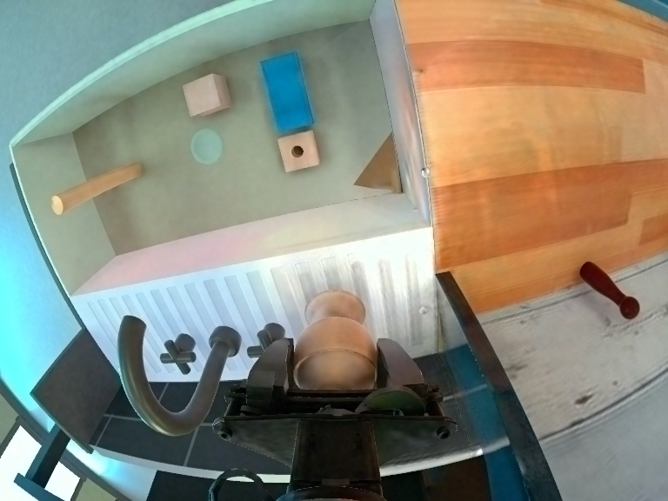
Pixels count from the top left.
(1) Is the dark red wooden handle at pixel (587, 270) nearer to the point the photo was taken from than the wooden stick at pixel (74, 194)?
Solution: no
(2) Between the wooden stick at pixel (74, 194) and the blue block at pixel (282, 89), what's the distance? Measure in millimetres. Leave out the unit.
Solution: 181
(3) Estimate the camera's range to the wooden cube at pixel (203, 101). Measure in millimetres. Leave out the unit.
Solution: 213
